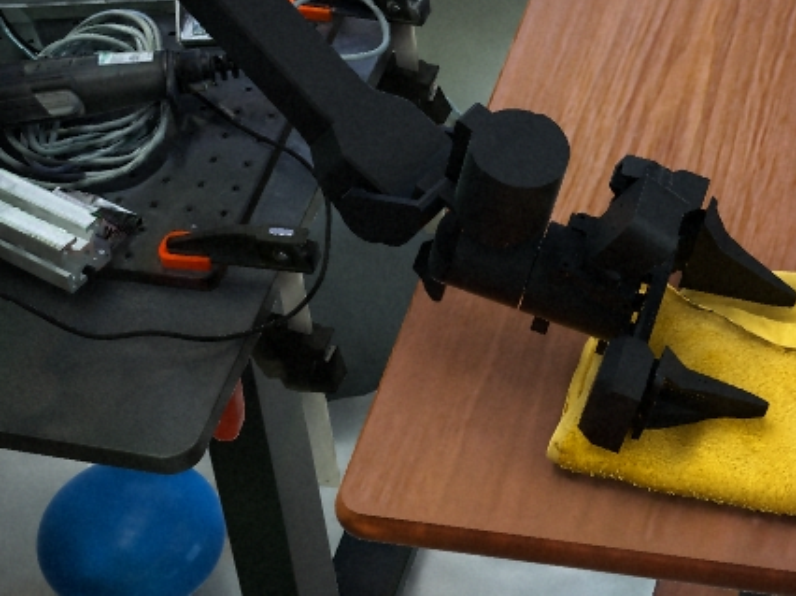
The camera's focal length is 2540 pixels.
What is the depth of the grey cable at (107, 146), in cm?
172.6
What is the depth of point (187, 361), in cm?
163.5
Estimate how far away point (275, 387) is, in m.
1.963
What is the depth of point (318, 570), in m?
2.140
